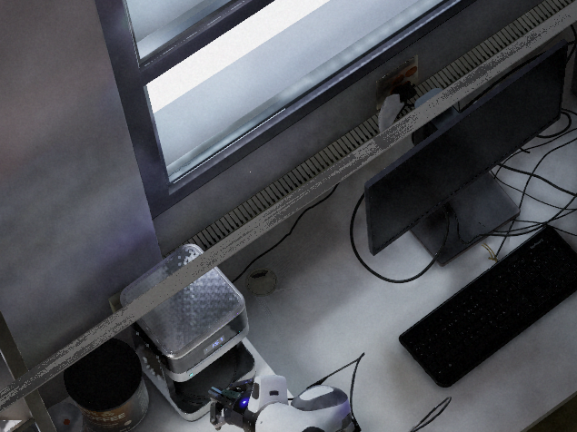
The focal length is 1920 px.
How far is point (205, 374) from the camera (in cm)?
417.4
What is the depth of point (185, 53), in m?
3.73
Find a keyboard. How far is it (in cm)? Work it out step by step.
Position in the image: (533, 291)
Edge pixels: (419, 364), (572, 249)
Span in the image = √((572 - 419)² + (364 - 249)²) = 191 px
Real span ≈ 45.6 cm
Distance from the camera = focal length · real span / span in the image = 1920 · 45.6 / 191 = 458.4 cm
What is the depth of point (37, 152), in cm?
348.9
